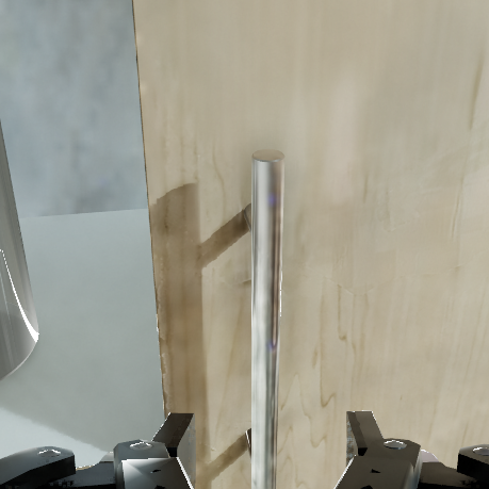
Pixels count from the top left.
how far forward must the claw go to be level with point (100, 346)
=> The gripper's remaining advance to be level with point (100, 346) is 24.7 cm.
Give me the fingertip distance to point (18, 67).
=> The distance from the fingertips to point (18, 67) is 44.6 cm.
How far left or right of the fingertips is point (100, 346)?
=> The TCP must translate sideways to align with point (100, 346), by 11.6 cm to the left.
